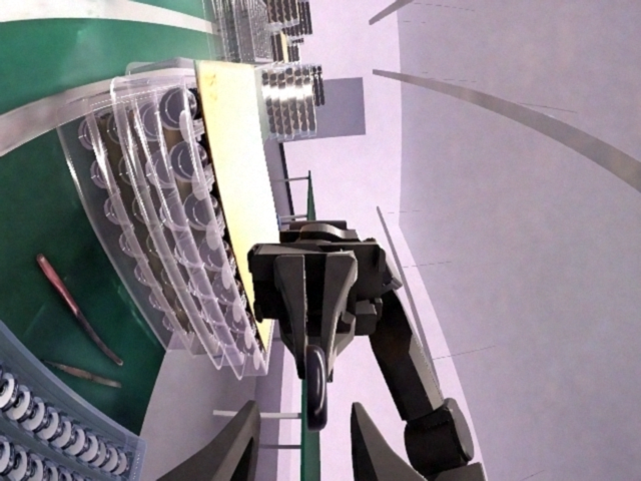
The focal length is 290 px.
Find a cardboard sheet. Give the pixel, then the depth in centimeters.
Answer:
[245,158], 39.1 centimeters

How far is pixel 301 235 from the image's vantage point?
249mm

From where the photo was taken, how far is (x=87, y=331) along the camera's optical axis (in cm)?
25.7

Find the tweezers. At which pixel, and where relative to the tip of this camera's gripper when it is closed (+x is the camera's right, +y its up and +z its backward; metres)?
(104, 381), offset (-0.266, -0.109, -0.163)

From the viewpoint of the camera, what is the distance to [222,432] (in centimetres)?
7.5

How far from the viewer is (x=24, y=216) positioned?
0.183 m

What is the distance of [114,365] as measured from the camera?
29.7cm

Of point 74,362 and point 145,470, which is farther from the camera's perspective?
point 145,470

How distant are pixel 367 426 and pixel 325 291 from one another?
0.298 feet

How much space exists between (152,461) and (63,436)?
1503mm

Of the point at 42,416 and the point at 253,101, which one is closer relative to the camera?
the point at 42,416

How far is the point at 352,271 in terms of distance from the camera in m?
0.179

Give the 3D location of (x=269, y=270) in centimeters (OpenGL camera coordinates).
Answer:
(-3.5, -2.0, -19.7)

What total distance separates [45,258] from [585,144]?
144.9cm

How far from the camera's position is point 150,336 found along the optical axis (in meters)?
0.396

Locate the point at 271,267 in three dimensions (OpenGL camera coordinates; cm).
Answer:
(-3.3, -1.8, -19.7)

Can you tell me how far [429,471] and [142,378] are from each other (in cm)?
50.5

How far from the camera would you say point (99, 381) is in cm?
25.7
